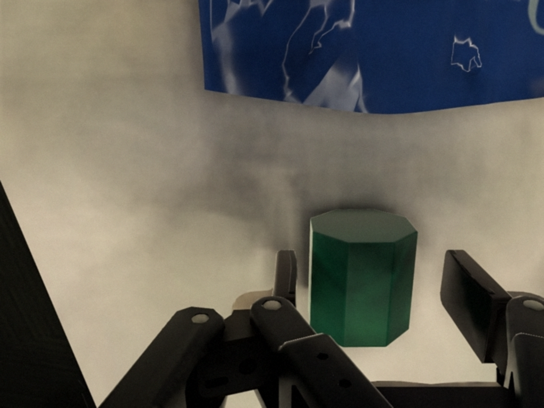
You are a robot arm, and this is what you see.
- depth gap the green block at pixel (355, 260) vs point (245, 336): 3.3 cm
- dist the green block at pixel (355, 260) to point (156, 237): 8.6 cm
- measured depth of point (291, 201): 18.1 cm
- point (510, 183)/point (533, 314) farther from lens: point (510, 183)
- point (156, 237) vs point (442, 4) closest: point (442, 4)
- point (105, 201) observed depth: 18.2 cm
